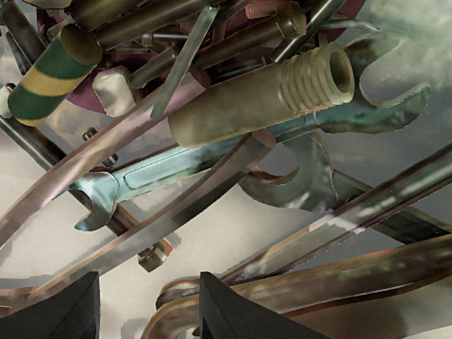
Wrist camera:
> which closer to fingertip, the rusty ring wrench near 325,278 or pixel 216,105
pixel 216,105
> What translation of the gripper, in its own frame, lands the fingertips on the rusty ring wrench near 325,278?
right: 0.063 metres, down: 0.023 metres, forward: 0.044 metres
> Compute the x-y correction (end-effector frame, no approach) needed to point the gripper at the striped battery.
left: 0.039 metres, up: 0.044 metres
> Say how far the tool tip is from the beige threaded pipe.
0.062 metres
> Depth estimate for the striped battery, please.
0.214 metres
